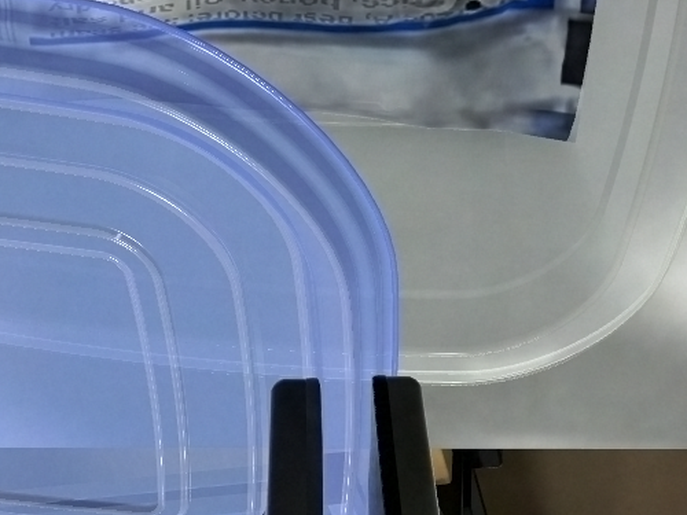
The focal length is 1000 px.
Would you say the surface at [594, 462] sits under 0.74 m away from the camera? no
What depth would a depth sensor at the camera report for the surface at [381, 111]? ~0.183 m
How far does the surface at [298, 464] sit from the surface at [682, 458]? ~1.569 m
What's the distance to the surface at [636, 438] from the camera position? ~0.280 m
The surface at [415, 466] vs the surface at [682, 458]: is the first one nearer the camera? yes
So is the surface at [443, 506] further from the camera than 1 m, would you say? no
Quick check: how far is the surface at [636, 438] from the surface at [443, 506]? ~0.306 m
